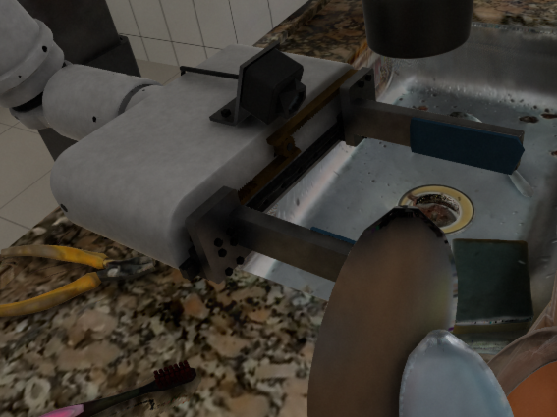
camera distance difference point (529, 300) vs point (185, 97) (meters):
0.190
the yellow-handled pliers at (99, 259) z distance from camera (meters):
0.449
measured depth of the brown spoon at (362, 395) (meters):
0.166
